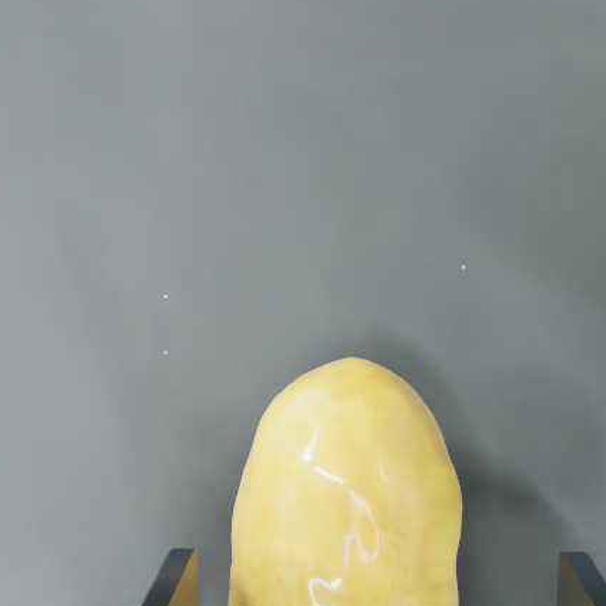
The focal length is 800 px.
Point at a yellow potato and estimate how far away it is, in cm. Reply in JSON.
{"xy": [349, 478], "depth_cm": 17.6}
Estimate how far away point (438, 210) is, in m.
0.283
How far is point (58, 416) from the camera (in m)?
0.258
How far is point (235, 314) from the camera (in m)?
0.270
